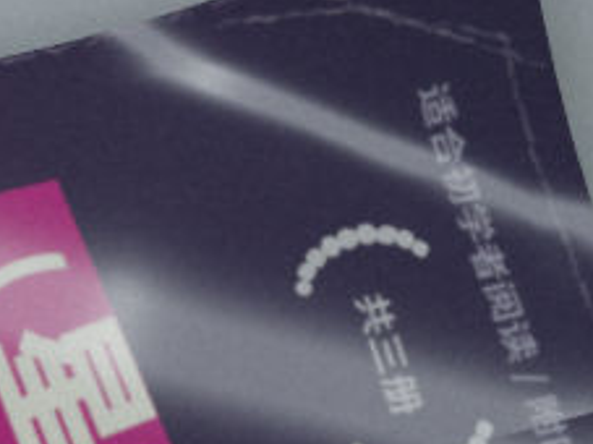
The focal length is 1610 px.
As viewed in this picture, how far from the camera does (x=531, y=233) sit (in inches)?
7.15

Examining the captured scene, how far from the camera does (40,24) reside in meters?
0.198

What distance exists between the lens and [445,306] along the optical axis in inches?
6.97

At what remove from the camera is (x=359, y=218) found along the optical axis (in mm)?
180

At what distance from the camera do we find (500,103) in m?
0.186

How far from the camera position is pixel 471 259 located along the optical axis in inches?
7.07

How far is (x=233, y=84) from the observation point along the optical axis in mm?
184

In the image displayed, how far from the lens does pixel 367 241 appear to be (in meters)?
0.179

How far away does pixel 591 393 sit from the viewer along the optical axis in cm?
17.5
